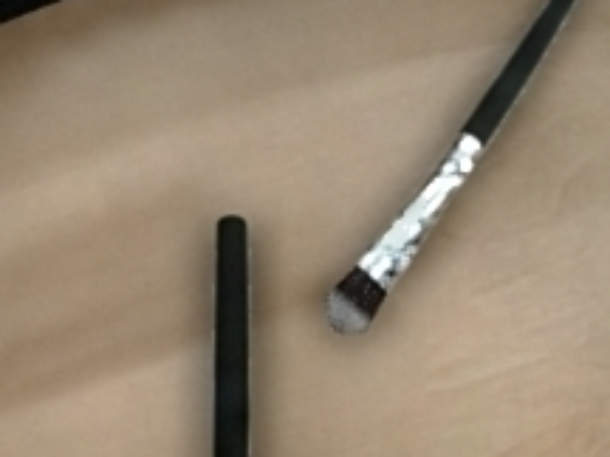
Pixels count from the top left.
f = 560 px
- The spot at pixel column 549, row 447 to the spot at pixel column 585, row 69, how far, in cm?
- 10.2 cm
- Which has the larger distance to the camera, the spot at pixel column 151, row 136 or the spot at pixel column 585, row 69?
- the spot at pixel column 585, row 69
- Distance of the spot at pixel column 521, row 390 from the lens, in cm?
- 12.0 cm
- What is the depth value of the spot at pixel column 552, row 196, in cm?
- 13.2 cm
- What is the distance between the camera and the spot at pixel column 549, row 447, in cm?
- 11.9 cm
- Quick one: depth of the spot at pixel column 63, row 43, in cm?
- 12.0 cm
